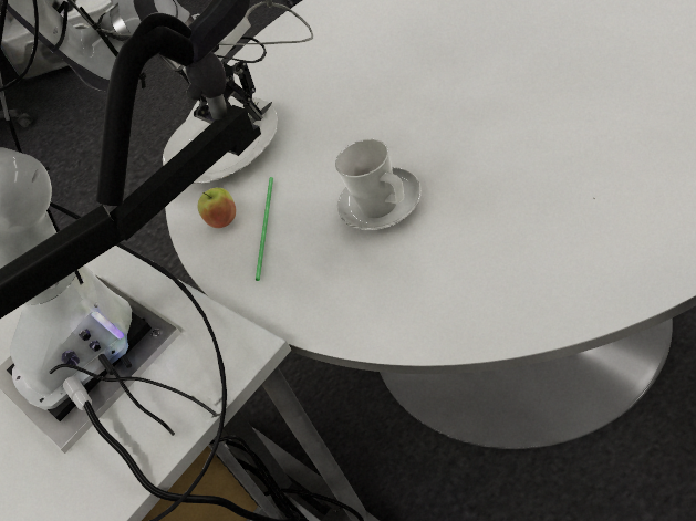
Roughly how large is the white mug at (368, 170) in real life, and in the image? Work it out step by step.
True size ≈ 12.8 cm
Edges: (354, 142), (389, 212)
Size in pixels = √((389 − 354)² + (212 − 142)²) = 78 px
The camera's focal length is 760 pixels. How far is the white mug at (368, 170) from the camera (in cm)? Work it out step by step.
Distance = focal length × true size / size in pixels = 760 × 12.8 / 78 = 124.7 cm
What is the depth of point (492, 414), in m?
1.75
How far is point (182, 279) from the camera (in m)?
2.47
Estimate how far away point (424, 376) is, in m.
1.88
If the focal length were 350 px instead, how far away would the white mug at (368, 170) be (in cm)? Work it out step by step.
Distance = focal length × true size / size in pixels = 350 × 12.8 / 78 = 57.4 cm
